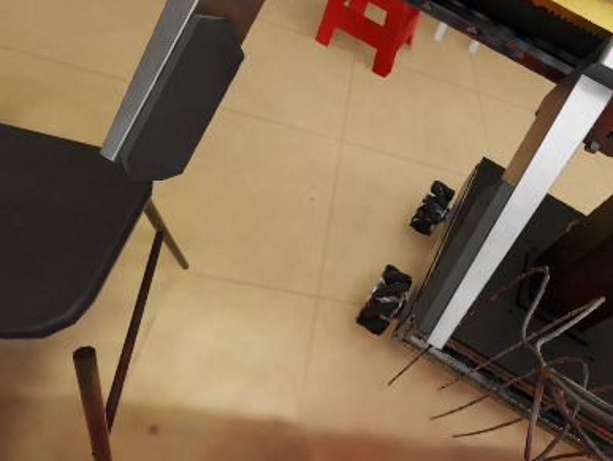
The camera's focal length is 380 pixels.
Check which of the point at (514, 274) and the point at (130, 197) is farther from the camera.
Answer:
point at (514, 274)
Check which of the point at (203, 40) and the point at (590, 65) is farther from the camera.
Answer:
point at (203, 40)
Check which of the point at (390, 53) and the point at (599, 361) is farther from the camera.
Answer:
point at (390, 53)
